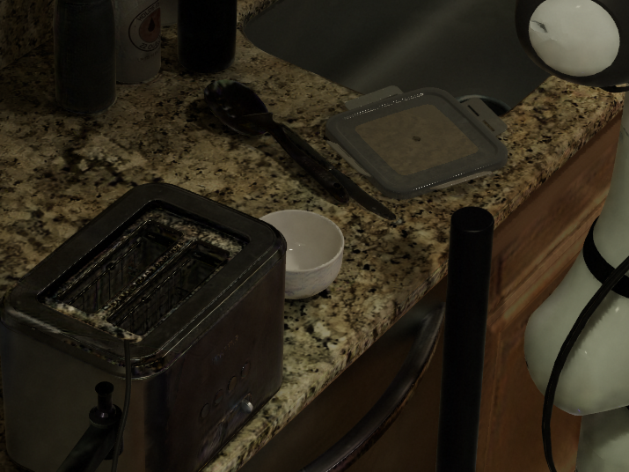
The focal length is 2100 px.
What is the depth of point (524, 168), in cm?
249.1
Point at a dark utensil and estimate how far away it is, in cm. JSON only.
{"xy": [242, 108], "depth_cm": 253.6}
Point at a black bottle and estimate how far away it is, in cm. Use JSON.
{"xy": [196, 19], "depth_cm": 255.5}
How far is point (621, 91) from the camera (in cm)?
156.2
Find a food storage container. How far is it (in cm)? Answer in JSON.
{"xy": [385, 135], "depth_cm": 251.1}
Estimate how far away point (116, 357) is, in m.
1.873
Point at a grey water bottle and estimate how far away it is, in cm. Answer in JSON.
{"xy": [81, 14], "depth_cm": 243.5}
